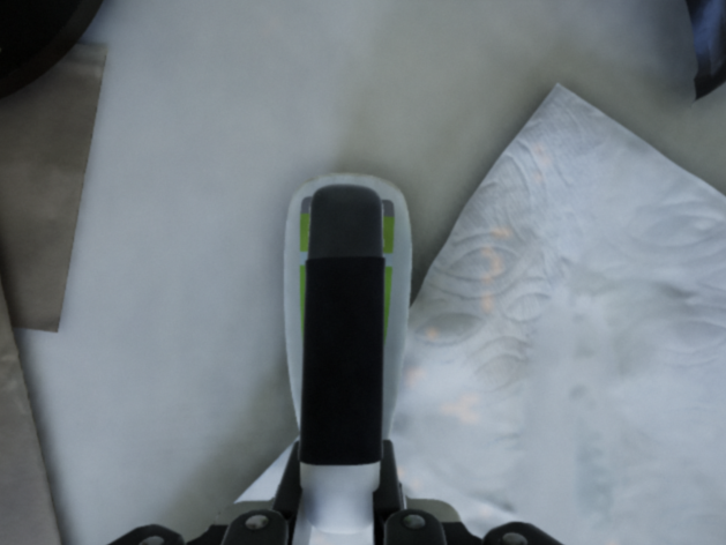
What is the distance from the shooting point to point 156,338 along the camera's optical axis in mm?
176

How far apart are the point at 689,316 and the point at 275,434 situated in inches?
6.19

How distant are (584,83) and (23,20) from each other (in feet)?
0.652

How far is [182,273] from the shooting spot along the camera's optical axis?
177mm

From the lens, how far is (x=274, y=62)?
0.589 feet

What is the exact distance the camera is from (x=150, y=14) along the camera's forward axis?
180 mm

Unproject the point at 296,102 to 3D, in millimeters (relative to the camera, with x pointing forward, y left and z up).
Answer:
(179, 26, 66)

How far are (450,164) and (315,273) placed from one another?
9.4 centimetres

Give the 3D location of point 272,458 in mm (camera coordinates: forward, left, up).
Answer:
(175, 34, -70)

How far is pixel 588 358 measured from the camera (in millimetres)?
176

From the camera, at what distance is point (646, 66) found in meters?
0.181

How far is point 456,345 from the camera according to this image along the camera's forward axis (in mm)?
155

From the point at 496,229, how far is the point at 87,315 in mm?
157

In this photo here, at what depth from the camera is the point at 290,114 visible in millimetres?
179

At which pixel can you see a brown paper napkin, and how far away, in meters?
(28,186), 0.175 meters
